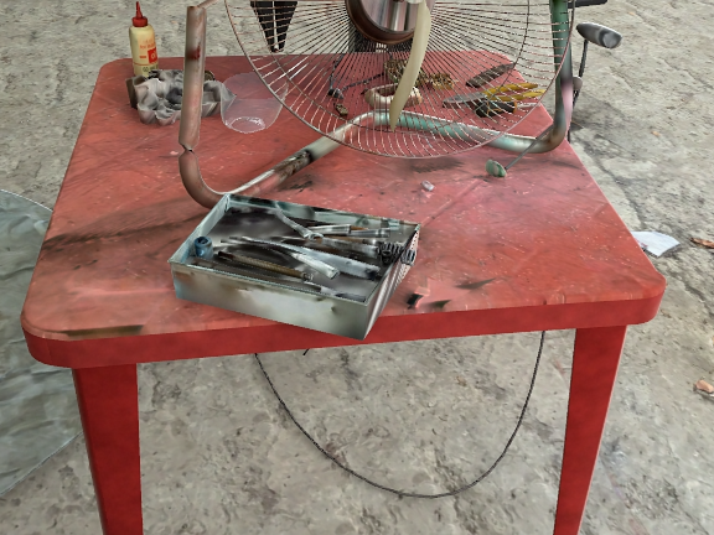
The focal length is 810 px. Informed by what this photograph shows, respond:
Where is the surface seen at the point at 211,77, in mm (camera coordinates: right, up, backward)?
(-222, 289, -1240)

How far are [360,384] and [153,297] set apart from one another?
85.3 cm

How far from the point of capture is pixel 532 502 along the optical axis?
4.701 feet

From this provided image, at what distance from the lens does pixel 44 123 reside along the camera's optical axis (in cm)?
253.9

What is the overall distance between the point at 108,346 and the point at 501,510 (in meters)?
0.849

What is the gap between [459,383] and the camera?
1.666 metres

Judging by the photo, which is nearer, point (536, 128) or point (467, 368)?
point (536, 128)

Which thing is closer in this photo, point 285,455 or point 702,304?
point 285,455

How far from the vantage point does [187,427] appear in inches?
61.35

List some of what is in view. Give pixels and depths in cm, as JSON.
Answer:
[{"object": "white paper scrap", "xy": [645, 240], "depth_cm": 209.5}]

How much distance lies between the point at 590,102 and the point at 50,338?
2347 millimetres

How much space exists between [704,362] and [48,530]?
133.6 cm

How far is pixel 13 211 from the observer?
2060mm

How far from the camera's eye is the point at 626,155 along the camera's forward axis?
250.5 centimetres

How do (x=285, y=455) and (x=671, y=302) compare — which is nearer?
(x=285, y=455)

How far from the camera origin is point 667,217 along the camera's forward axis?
2.218 meters

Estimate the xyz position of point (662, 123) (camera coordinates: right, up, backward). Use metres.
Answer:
(1.010, 0.477, -2.669)

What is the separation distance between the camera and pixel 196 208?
1.006 metres
